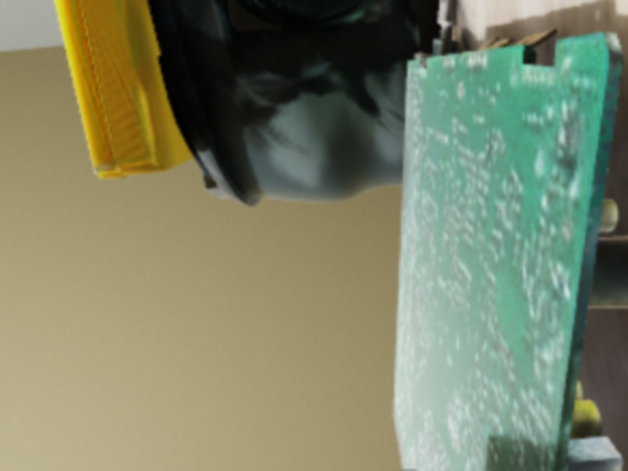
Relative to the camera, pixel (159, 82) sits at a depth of 10 inches.
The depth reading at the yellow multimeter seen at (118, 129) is 10 inches.
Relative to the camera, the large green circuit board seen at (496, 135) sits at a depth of 4 inches.
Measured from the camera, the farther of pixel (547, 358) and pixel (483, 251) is pixel (483, 251).
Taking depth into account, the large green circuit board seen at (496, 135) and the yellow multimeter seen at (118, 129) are 7 inches apart.
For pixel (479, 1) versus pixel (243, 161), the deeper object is pixel (243, 161).
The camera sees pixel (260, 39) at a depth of 10 inches.
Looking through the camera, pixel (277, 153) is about 10 inches away.
